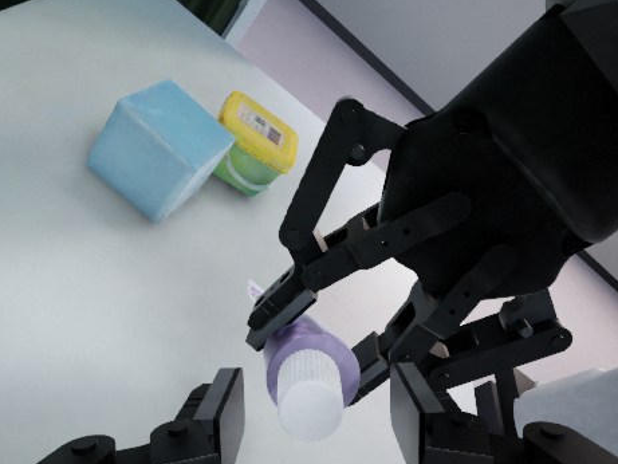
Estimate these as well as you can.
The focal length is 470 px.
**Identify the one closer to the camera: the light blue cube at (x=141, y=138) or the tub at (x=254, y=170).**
The light blue cube.

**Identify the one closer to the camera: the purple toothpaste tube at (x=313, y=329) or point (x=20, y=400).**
The purple toothpaste tube at (x=313, y=329).

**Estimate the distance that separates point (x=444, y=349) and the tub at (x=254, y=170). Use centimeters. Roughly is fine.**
29 cm.

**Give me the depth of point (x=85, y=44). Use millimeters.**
455 mm.

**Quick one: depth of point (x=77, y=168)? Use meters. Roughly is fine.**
0.36 m.

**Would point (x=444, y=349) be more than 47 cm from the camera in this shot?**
No.

